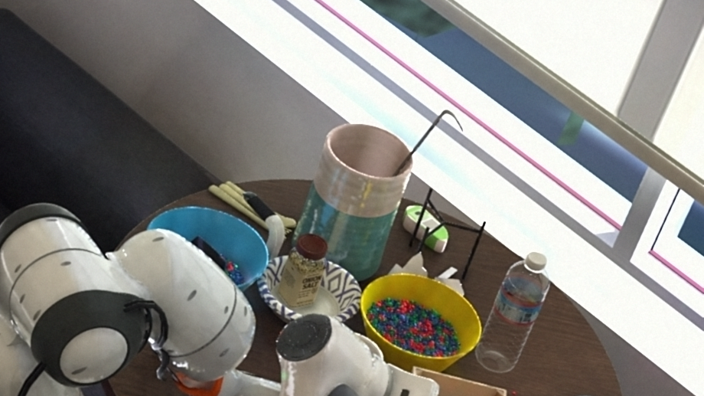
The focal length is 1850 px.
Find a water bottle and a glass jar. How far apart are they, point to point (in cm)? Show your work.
Water bottle: pixel (517, 325), depth ≈ 258.1 cm
Glass jar: pixel (307, 279), depth ≈ 259.8 cm
Gap across the image ≈ 30.0 cm
Depth gap = 259.8 - 258.1 = 1.7 cm
Distance = √(gap across the image² + depth gap²) = √(30.0² + 1.7²) = 30.0 cm
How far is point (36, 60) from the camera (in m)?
3.757
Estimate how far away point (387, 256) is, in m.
2.786
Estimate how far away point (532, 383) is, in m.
2.651
